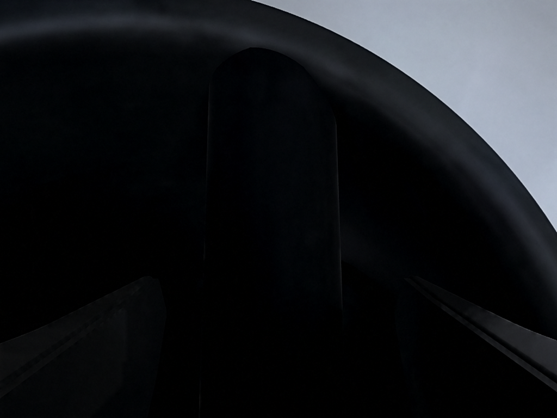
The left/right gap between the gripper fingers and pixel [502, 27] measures 3.9 in to the right.
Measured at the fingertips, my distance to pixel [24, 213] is 2.9 in.
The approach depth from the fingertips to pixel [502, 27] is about 6.7 in.
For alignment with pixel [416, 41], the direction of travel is right.
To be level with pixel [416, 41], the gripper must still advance 6.7 in.
